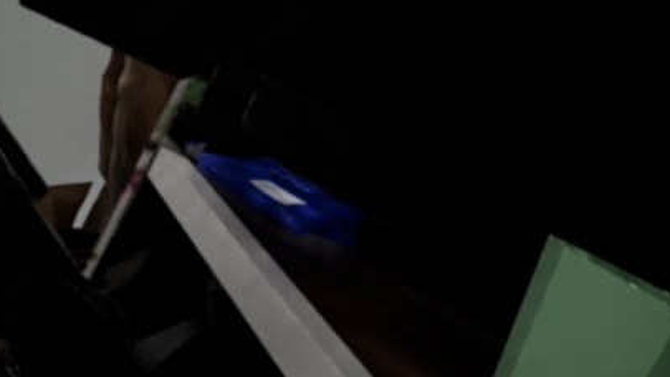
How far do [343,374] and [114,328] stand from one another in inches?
12.98

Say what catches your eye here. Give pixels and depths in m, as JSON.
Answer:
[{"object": "blue wipes pack", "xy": [247, 176], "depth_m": 0.870}]

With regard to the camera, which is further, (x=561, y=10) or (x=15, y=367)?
(x=561, y=10)

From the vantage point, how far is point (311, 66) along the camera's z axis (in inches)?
19.37

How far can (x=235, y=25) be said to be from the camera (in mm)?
451

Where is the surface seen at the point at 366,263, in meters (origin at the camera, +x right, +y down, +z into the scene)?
(0.019, 0.045, 0.861)

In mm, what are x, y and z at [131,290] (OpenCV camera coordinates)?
(-129, 64, 918)

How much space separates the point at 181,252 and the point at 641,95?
334 mm

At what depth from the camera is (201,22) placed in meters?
0.447

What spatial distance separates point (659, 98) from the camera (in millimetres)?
1005

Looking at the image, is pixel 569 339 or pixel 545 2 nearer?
pixel 569 339

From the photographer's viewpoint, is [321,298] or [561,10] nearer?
[321,298]

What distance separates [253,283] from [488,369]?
0.446 feet

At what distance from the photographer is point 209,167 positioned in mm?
871

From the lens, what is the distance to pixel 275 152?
93.9 cm

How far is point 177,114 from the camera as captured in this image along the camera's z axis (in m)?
0.900

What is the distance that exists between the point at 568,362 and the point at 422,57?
127mm

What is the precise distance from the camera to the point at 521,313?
0.518m
